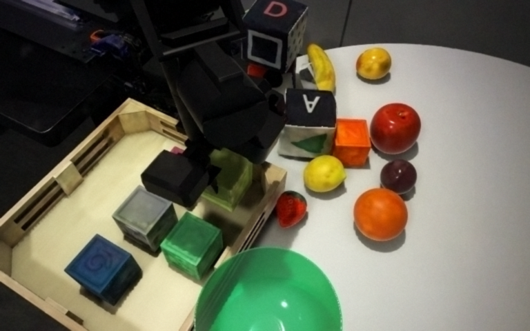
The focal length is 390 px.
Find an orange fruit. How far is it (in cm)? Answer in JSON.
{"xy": [386, 222], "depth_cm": 49.4}
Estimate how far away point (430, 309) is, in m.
0.49
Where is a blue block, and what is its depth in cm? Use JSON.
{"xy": [109, 267], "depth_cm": 45.1}
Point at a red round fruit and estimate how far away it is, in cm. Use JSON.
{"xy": [397, 127], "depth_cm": 57.7}
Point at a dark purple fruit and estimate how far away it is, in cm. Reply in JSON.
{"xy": [400, 172], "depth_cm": 55.3}
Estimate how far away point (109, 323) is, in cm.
46.5
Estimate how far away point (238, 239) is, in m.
0.48
